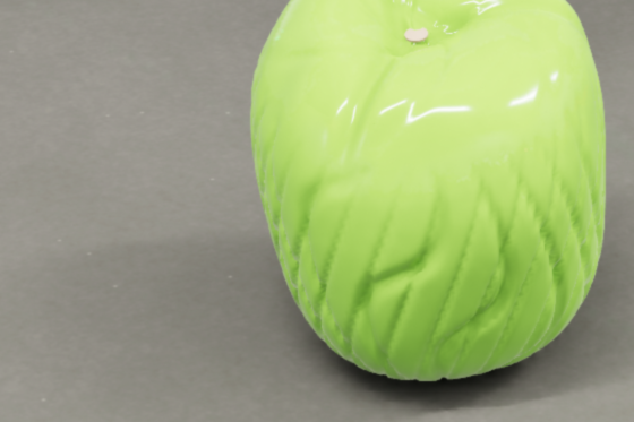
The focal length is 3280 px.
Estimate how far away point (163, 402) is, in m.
0.627
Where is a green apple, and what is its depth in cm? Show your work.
Position in the image: (453, 270)
Edge pixels: (254, 164), (605, 164)
Size in pixels = 605 - 254 = 351 px
Physical size ~ 6.5 cm
Distance = focal length * physical size / size in pixels = 3280 * 6.5 / 351 = 60.7 cm
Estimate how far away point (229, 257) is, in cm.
67.4
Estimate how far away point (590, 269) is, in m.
0.620
